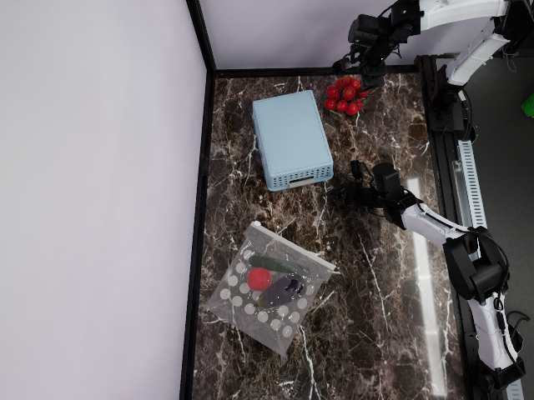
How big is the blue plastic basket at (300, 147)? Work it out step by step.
Actual size ≈ 29.4 cm
Edges: (282, 95), (302, 185)
Apparent size = sqrt((302 - 282)^2 + (185 - 95)^2) = 92 px
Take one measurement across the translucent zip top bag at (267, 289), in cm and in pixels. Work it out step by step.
Actual size ≈ 27.6 cm
Edges: (244, 332), (294, 243)
Apparent size = sqrt((294 - 244)^2 + (332 - 243)^2) = 102 px
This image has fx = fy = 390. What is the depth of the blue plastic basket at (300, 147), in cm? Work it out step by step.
Distance = focal length * actual size / apparent size = 390 * 29.4 / 92 = 124.6 cm
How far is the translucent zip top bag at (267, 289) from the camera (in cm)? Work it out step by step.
Distance = focal length * actual size / apparent size = 390 * 27.6 / 102 = 105.5 cm
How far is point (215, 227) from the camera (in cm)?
116.8
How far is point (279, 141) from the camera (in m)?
1.164
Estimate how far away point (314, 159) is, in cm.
113.7
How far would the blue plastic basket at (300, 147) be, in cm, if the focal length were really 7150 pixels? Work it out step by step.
Distance = focal length * actual size / apparent size = 7150 * 29.4 / 92 = 2284.9 cm
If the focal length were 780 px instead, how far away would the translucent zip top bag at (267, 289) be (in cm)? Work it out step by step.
Distance = focal length * actual size / apparent size = 780 * 27.6 / 102 = 211.1 cm
